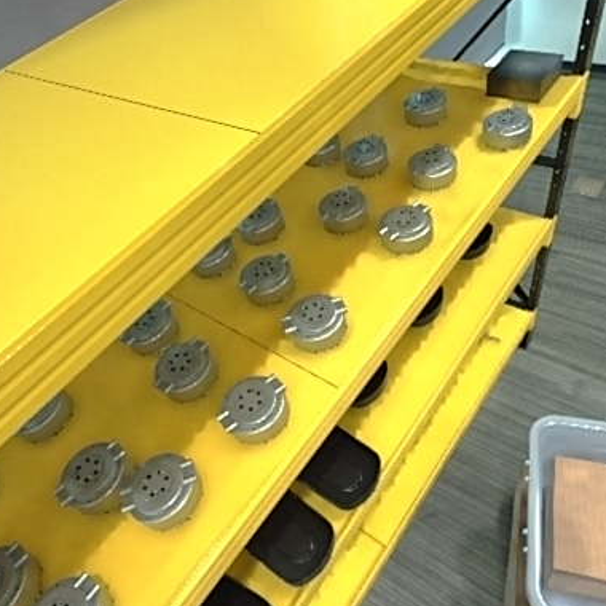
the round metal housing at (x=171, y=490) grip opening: 3.8 in.
